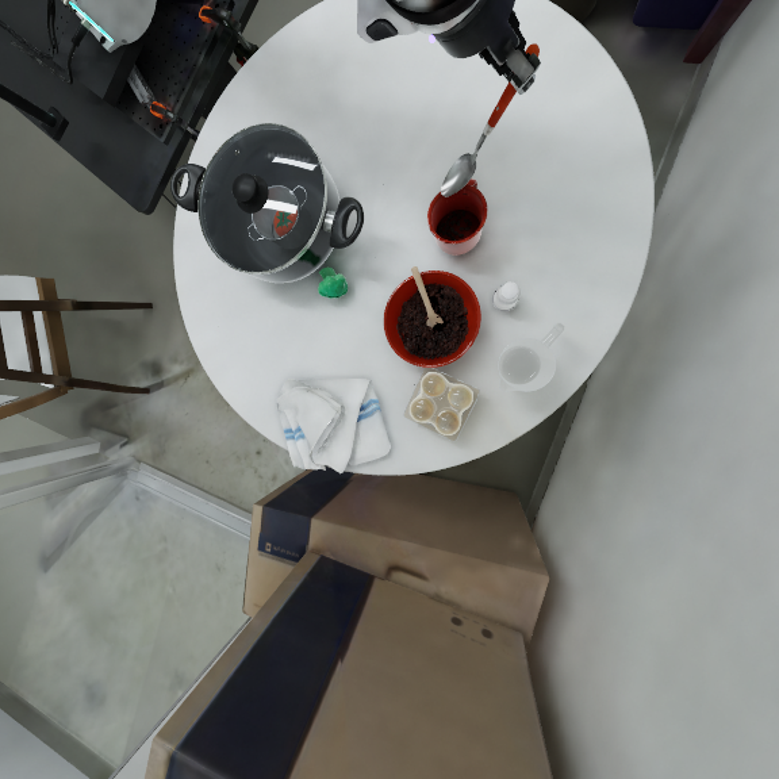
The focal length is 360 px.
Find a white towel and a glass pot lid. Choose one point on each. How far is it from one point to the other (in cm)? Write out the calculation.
White towel: at (342, 414), depth: about 69.8 cm
Glass pot lid: at (283, 200), depth: about 58.3 cm
Offset in the image plane: about 36.7 cm
Depth offset = 69.8 - 58.3 = 11.5 cm
Distance = sqrt(offset in the image plane^2 + depth offset^2) = sqrt(36.7^2 + 11.5^2) = 38.5 cm
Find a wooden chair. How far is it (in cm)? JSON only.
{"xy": [22, 336], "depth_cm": 146.3}
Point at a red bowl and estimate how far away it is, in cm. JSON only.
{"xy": [459, 283], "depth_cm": 59.0}
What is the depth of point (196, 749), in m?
0.470
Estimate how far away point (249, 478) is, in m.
1.666
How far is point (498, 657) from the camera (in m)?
0.737
